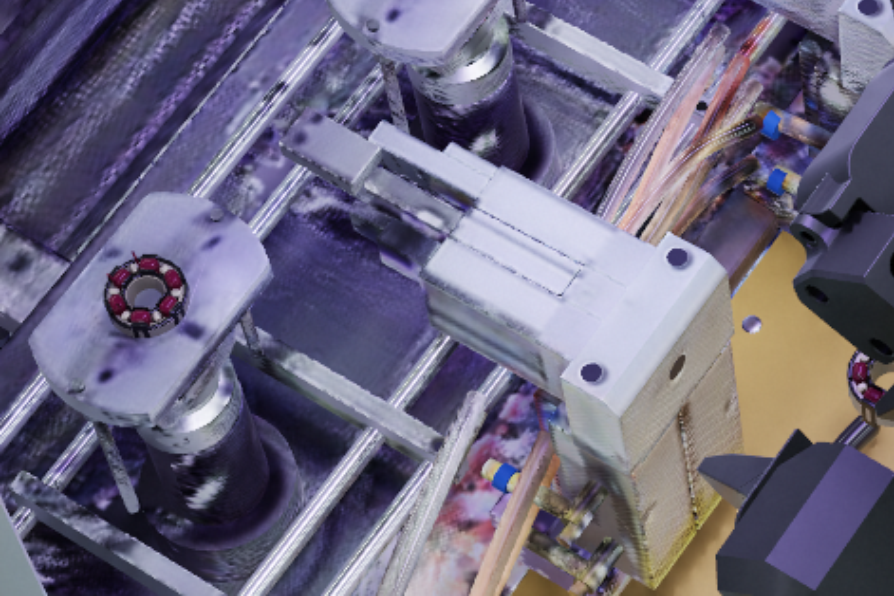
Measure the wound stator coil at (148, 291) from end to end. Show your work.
Actual size ≈ 2.8 cm
Edges: (114, 326), (176, 264)
Apparent size = √((176 − 114)² + (326 − 264)²) = 88 px
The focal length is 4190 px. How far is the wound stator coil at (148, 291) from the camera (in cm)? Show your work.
Distance = focal length × actual size ÷ apparent size = 4190 × 2.8 ÷ 88 = 133.3 cm
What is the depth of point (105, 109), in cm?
174.2
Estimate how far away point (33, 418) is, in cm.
147.2
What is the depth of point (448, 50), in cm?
136.0
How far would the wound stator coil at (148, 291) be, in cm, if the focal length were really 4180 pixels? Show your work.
Distance = focal length × actual size ÷ apparent size = 4180 × 2.8 ÷ 88 = 133.0 cm
